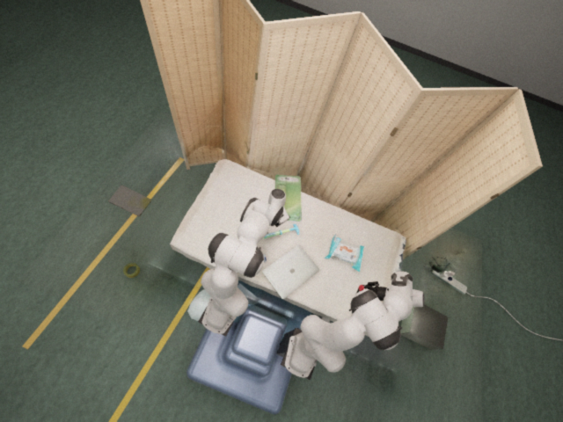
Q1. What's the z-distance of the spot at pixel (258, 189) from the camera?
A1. The camera is 6.6 feet from the spot at pixel (258, 189).

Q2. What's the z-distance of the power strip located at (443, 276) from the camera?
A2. It's roughly 8.9 feet from the lens.

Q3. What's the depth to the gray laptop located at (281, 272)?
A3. Depth: 5.7 feet.

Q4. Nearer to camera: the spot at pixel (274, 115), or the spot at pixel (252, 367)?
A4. I'd say the spot at pixel (252, 367).

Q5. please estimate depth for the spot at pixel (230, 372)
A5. About 6.1 feet.

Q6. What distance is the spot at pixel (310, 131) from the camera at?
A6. I'd say 7.1 feet.

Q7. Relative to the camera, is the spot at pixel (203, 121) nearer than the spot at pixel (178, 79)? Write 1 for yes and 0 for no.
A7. 0

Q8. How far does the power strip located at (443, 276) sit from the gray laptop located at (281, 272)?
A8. It comes to 6.0 feet.

